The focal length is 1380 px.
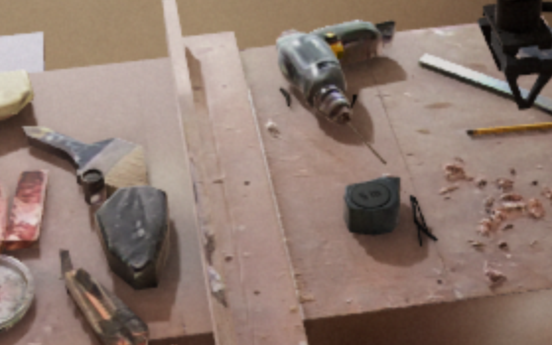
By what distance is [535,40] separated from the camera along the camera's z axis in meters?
1.704

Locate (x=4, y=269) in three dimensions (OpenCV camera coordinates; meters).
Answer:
(-0.342, 0.122, 1.745)

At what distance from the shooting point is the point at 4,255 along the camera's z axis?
175.2 centimetres

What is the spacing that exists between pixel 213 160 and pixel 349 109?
204 millimetres

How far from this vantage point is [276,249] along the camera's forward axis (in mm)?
1743

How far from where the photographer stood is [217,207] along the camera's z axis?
5.948 ft

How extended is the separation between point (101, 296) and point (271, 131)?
15.99 inches

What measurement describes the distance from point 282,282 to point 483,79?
0.521 m

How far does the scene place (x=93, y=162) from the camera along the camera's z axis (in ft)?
6.205

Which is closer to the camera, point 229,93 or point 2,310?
point 2,310

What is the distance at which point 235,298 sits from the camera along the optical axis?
1.674 m

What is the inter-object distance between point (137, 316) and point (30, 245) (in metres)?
0.211

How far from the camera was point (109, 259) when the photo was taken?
5.671 ft

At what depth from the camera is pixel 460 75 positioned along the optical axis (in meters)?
2.038

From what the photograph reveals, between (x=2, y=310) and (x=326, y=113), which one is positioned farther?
(x=326, y=113)

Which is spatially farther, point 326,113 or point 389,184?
point 326,113

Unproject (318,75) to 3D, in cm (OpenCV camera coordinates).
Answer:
(6.0, -13.7, 196.0)

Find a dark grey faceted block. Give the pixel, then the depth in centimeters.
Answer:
(142,227), 174.4 centimeters
